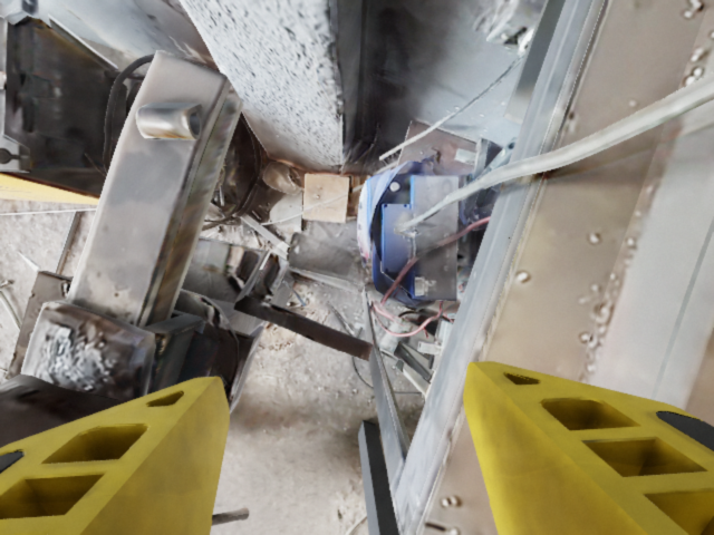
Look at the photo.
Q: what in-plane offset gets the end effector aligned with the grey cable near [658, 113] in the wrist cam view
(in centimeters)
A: 8.7 cm to the right, 5.3 cm up.
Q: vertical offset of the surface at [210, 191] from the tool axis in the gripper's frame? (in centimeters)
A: 3.2 cm down.
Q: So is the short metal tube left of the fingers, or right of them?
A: Left.
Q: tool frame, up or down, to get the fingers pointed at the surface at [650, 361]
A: Down.
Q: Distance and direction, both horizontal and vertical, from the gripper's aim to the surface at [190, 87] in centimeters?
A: 9.8 cm to the left, 4.4 cm up.
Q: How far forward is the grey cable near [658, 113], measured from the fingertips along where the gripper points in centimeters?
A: 4.3 cm.
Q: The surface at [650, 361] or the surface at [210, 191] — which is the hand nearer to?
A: The surface at [650, 361].
